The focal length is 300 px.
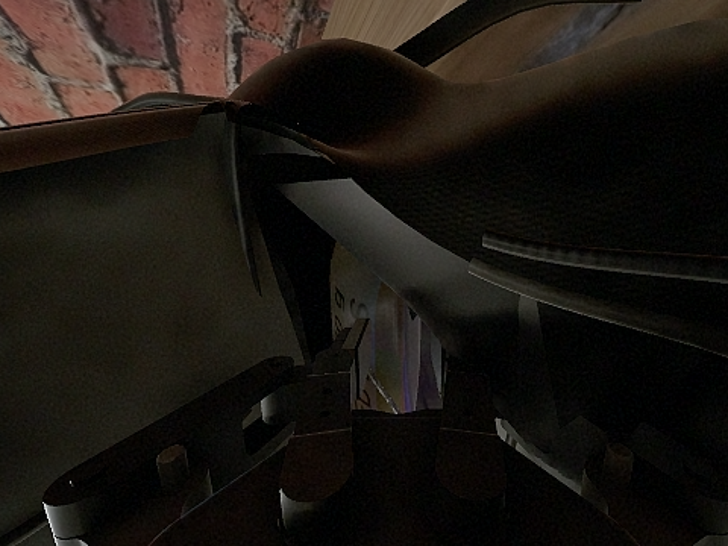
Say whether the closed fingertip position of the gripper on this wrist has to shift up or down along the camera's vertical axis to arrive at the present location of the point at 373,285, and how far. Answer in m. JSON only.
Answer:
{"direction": "up", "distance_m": 0.026}

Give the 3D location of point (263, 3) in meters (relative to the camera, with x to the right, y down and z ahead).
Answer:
(-0.111, -0.316, 0.379)

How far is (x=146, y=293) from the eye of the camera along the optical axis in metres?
0.109

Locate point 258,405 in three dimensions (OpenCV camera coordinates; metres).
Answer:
(-0.044, 0.059, 0.144)

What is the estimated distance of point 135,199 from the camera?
4.15 inches

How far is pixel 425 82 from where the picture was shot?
113 millimetres

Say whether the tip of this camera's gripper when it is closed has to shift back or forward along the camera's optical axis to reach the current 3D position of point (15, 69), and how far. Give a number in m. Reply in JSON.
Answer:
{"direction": "forward", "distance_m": 0.285}

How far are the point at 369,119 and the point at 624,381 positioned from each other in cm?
11.0

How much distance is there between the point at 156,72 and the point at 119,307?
19.42 inches

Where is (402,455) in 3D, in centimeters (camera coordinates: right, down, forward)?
(0.9, 4.0, 6.5)

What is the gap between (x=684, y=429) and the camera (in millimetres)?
59

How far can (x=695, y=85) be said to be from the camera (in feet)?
0.125

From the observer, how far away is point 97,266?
102 mm

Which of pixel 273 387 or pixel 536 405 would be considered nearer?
pixel 536 405

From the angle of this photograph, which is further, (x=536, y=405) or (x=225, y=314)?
(x=225, y=314)

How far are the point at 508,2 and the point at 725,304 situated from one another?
0.464ft

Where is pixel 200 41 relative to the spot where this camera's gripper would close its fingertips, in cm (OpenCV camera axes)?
(-21.9, -32.7, 27.6)

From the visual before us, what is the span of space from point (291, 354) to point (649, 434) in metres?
0.133

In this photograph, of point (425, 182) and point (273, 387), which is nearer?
point (425, 182)

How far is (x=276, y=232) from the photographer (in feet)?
0.977

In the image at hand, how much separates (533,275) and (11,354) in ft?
0.432

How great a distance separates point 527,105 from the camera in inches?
2.34

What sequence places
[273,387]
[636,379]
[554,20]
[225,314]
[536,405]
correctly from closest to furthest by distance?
1. [636,379]
2. [536,405]
3. [273,387]
4. [225,314]
5. [554,20]

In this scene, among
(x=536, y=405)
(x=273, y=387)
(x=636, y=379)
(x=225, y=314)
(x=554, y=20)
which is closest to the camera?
(x=636, y=379)

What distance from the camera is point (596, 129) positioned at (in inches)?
1.77

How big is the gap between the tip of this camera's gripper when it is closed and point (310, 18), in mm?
445

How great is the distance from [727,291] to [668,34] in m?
0.057
